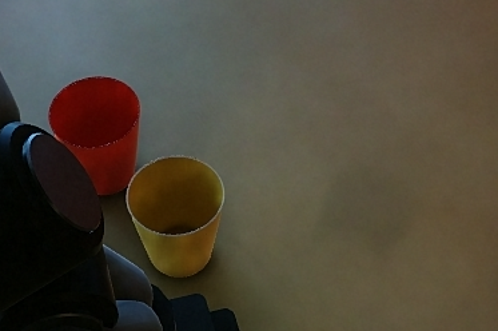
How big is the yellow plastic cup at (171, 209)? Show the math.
Physical span: about 9.9 cm
Edge pixels: (158, 270), (184, 156)
Apparent span = sqrt((184 - 158)^2 + (270 - 156)^2) = 117 px
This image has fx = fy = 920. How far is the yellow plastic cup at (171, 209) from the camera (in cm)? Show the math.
Distance from the camera = focal length * physical span / apparent span = 920 * 9.9 / 117 = 77.8 cm
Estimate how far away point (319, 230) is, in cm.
80.2
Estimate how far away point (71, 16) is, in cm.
95.6
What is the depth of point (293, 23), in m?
0.923
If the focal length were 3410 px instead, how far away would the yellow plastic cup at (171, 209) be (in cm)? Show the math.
Distance from the camera = focal length * physical span / apparent span = 3410 * 9.9 / 117 = 288.5 cm
